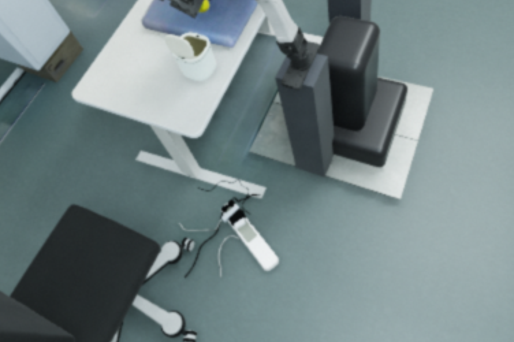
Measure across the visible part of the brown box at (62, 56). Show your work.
Actual span: about 33.0 cm
Edge pixels: (35, 75), (80, 45)
Apparent span = sqrt((80 - 35)^2 + (75 - 45)^2) = 54 px
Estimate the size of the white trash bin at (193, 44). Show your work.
Actual span: about 18.4 cm
Edge pixels: (183, 34), (206, 79)
Apparent span = sqrt((206 - 183)^2 + (79 - 34)^2) = 51 px
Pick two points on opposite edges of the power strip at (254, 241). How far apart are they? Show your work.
Actual span: about 34.7 cm
Edge pixels: (224, 205), (274, 265)
Apparent span = sqrt((274 - 224)^2 + (265 - 205)^2) = 78 px
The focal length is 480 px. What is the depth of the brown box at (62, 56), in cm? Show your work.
Distance = focal length * actual span / apparent span = 480 * 33.0 / 54 = 293.3 cm
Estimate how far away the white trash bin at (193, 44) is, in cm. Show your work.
Distance = focal length * actual span / apparent span = 480 * 18.4 / 51 = 173.2 cm
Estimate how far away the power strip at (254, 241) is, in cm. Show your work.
Distance = focal length * actual span / apparent span = 480 * 34.7 / 78 = 213.5 cm
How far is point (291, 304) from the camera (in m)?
1.943
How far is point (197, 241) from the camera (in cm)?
217.5
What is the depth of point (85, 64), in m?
2.963
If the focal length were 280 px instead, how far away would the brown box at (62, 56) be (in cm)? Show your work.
Distance = focal length * actual span / apparent span = 280 * 33.0 / 54 = 171.1 cm
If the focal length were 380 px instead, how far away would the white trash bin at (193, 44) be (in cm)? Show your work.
Distance = focal length * actual span / apparent span = 380 * 18.4 / 51 = 137.1 cm
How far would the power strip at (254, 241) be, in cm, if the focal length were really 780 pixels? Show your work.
Distance = focal length * actual span / apparent span = 780 * 34.7 / 78 = 347.0 cm
